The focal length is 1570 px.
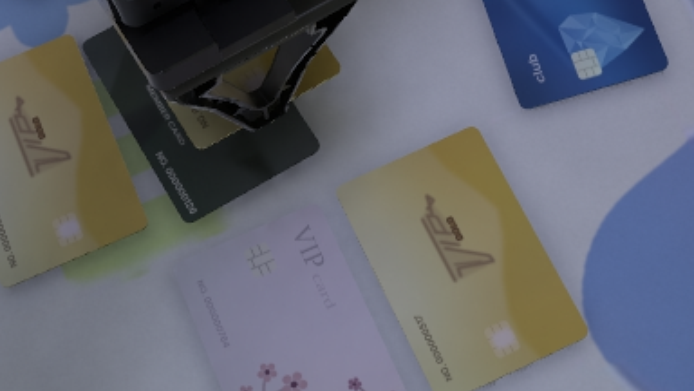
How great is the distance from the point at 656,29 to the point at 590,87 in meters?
0.034

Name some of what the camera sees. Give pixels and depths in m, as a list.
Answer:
- pale pink floral card (338, 368): 0.512 m
- blue card (597, 33): 0.553 m

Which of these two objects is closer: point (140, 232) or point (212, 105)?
point (212, 105)

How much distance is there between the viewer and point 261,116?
505 mm

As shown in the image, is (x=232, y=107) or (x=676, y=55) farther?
(x=676, y=55)

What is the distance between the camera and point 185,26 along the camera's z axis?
1.399 ft

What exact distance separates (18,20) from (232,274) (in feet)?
0.443

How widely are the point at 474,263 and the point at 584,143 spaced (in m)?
0.059

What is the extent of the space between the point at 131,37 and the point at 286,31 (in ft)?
0.141

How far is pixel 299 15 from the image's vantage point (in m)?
0.437

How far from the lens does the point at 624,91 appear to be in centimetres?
54.5

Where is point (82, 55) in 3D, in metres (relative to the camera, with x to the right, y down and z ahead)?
(-0.097, -0.051, 0.575)

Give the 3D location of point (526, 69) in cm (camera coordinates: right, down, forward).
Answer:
(6.3, -4.4, 55.0)

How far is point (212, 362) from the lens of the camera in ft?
1.698

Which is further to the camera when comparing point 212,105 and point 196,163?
point 196,163

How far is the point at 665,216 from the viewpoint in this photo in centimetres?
52.4

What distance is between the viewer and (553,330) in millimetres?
509

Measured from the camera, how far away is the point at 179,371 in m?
0.520
